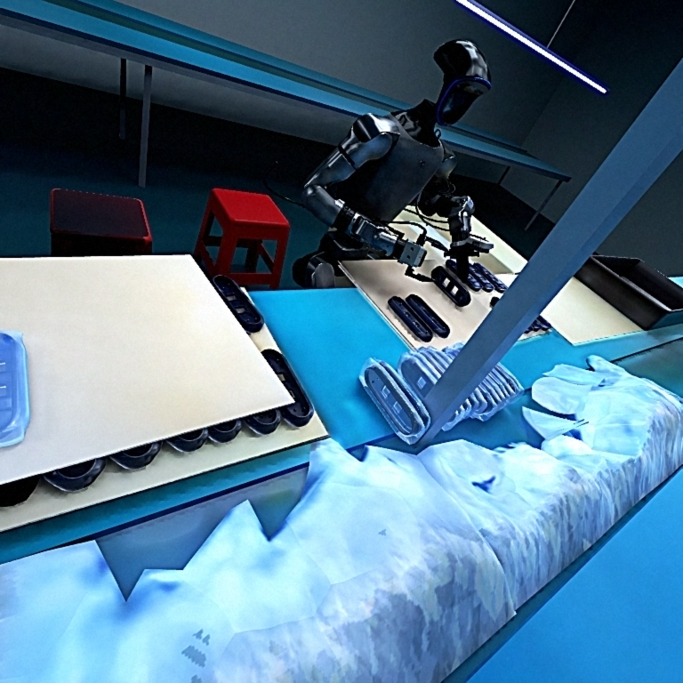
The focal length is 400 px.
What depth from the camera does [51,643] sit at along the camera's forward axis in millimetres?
342

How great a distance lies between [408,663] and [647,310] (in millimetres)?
1699

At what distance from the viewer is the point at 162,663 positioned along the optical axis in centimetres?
34.5

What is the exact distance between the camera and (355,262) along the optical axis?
111.3 cm

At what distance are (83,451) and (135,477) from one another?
6.4 centimetres

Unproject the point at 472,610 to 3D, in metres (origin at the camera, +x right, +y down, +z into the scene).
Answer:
(0.161, 0.331, 0.490)

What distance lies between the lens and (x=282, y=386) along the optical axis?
0.630 metres

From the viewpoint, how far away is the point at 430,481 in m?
0.609

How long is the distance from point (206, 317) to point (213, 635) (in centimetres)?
46.1

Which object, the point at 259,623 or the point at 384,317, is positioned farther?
the point at 384,317

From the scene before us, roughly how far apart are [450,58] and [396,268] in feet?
1.691

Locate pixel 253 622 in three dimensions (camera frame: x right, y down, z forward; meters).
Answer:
(-0.084, 0.268, 0.380)

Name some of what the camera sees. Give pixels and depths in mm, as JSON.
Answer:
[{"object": "crumpled bag", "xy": [650, 397], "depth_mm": 947}]

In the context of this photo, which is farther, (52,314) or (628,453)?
(628,453)

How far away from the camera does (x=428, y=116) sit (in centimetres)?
93.0

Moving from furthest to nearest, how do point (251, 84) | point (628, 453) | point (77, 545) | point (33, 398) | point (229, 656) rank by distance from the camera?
point (251, 84)
point (628, 453)
point (33, 398)
point (77, 545)
point (229, 656)

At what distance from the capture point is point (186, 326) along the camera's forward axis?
650mm

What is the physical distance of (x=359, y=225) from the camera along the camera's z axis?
0.966m
